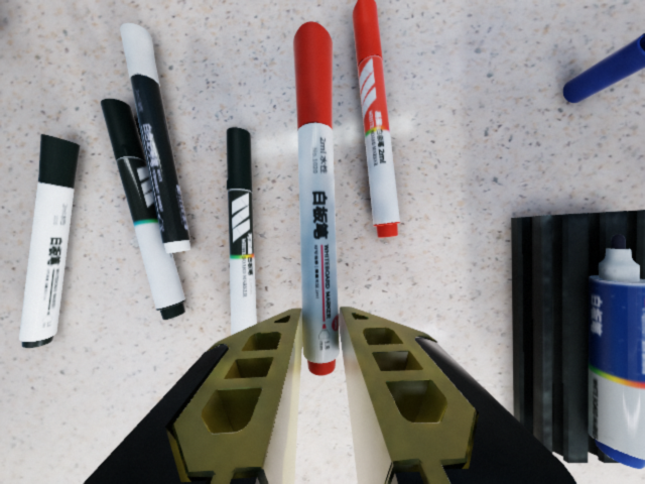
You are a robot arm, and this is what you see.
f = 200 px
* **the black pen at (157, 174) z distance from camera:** 0.125 m
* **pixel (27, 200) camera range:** 0.145 m
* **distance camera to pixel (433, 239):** 0.135 m
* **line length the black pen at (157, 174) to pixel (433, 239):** 0.185 m
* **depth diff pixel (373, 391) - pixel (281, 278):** -0.098 m
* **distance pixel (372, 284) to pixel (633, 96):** 0.205 m
